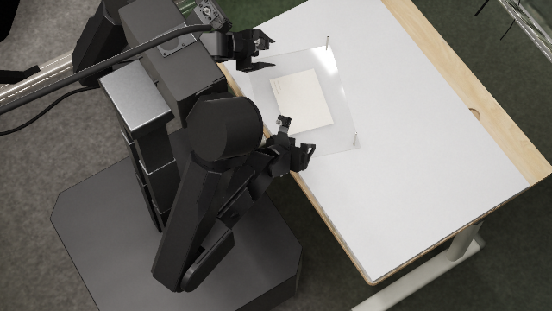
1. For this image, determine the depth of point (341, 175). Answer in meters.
2.27m
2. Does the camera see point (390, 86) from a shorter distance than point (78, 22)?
yes
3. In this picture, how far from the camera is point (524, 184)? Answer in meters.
2.26m
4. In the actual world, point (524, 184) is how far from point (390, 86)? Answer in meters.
0.45m
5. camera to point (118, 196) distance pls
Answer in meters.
2.62m
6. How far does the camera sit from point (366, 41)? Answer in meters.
2.46m
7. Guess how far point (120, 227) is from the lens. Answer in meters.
2.58m
